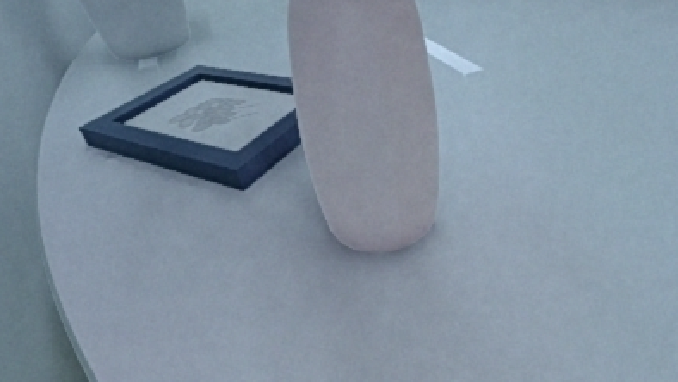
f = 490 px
what is distance between the spot at pixel 536,59 and the pink vase seen at 355,88
Report lengths in centimeters. Answer: approximately 25.7 centimeters
Which is further into the scene, the spot at pixel 195,289 or the pink vase seen at 355,88? Answer: the spot at pixel 195,289
Does the spot at pixel 536,59 or the spot at pixel 104,267 sit farther from the camera? Answer: the spot at pixel 536,59
Which is nearest the camera out of the spot at pixel 286,136 and the spot at pixel 374,379? Answer: the spot at pixel 374,379
Let me know the depth of the spot at pixel 443,116. Report lengths in centimeters. Answer: approximately 32.3 centimeters
What is the depth value of the spot at pixel 76,140 (centimeters)? Answer: approximately 38.4 centimeters
